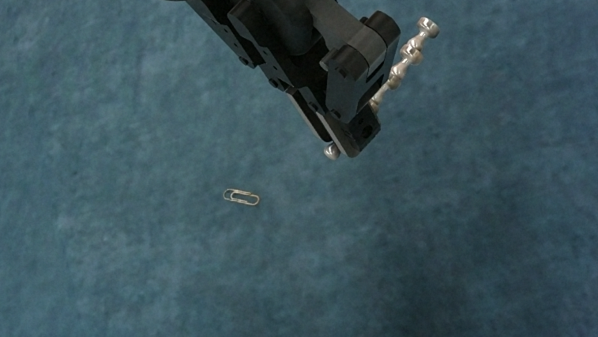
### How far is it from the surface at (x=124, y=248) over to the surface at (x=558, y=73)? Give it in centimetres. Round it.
29 cm

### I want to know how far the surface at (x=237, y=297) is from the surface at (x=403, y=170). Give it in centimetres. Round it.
12 cm

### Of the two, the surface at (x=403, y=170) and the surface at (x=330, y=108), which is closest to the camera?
the surface at (x=330, y=108)

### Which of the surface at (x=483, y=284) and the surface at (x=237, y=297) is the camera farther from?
the surface at (x=237, y=297)

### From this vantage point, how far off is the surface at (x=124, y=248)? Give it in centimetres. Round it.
56 cm

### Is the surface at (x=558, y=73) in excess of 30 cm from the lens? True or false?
true

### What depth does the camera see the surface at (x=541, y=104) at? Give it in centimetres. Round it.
46 cm

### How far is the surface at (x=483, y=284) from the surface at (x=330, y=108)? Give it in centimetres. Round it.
14 cm

